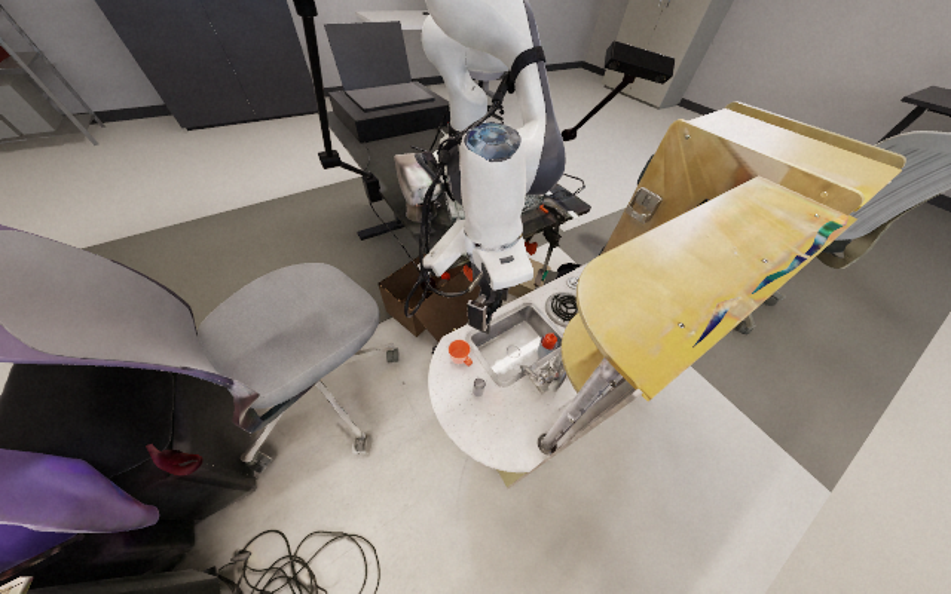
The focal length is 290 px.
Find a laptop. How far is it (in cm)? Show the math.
Pixel: (358, 60)
Endpoints: (366, 22), (393, 108)
Size in the image = √((393 − 366)² + (108 − 22)²) = 90 px
Physical size ≈ 38.7 cm
Depth = focal length × physical size / size in the image = 290 × 38.7 / 90 = 124.7 cm
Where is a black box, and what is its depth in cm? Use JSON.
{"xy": [378, 119], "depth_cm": 117.4}
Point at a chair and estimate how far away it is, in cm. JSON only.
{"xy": [37, 312], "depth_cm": 47.5}
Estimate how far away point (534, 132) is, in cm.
41.1
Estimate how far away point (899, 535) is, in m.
1.039
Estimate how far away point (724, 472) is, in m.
1.132
